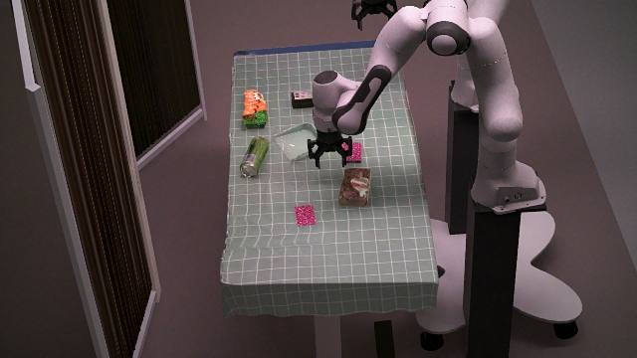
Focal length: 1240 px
Estimate the distance between the camera and the point at (466, 118). Use meters.
Answer:
Around 4.12 meters.
Along the viewing direction, how far away is the green drink can @ (256, 154) in meters?
Answer:
It's 3.87 meters away.
What's the distance to the point at (532, 254) from the camera position in meters?
Answer:
Approximately 4.37 meters.
What's the distance from my viewpoint to the brown patterned box @ (359, 178) in meters?
Answer:
The brown patterned box @ (359, 178) sits about 3.80 meters away.
Which is more close to camera, the point at (505, 321) or the point at (503, 60)?
Answer:
Should be the point at (503, 60).
Going by depth from the camera, is the point at (592, 136) the nearer one relative to the point at (315, 110)? (yes/no)
Answer:
No
The point at (470, 105) is how far from the camera in meters?
Answer:
4.08 meters.
